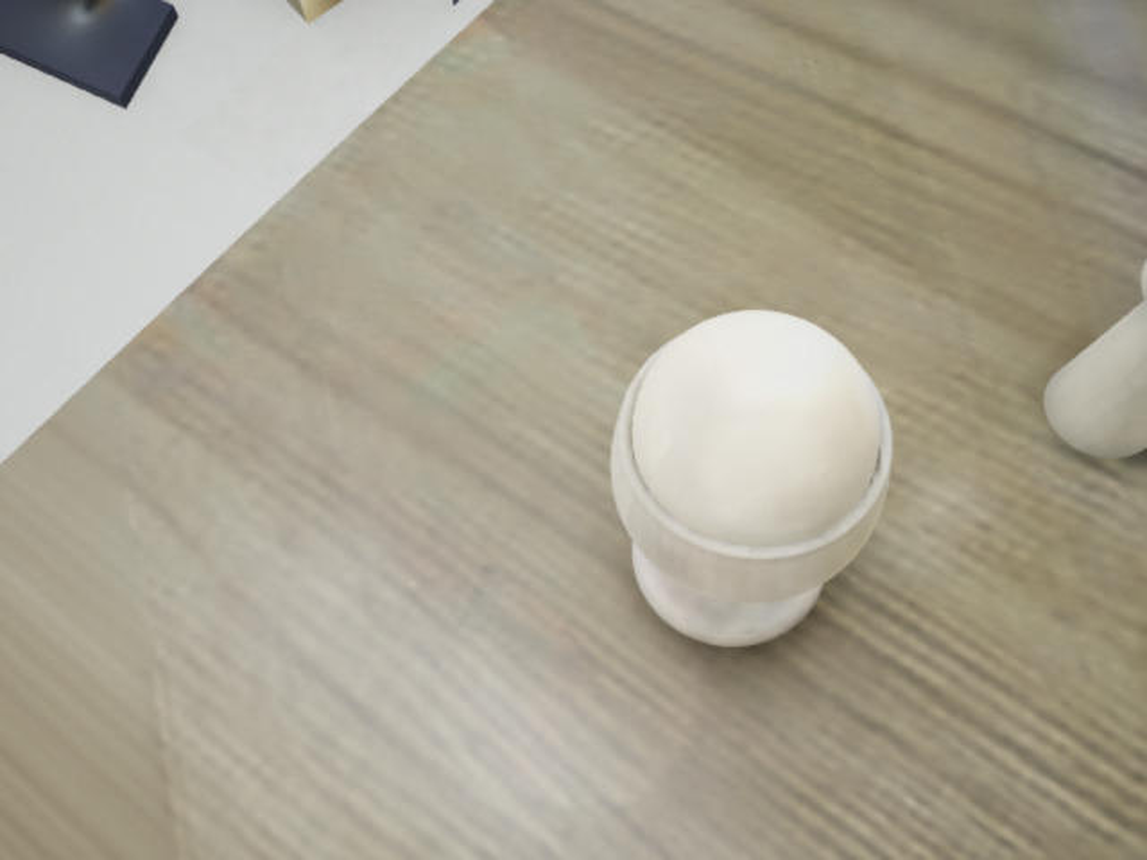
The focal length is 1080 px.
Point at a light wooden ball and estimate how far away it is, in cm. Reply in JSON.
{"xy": [769, 461], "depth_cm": 16.2}
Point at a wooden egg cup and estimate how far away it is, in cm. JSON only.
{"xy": [692, 599], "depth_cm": 22.1}
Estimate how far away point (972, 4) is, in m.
0.305
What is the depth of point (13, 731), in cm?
22.3
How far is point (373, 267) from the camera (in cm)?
27.4
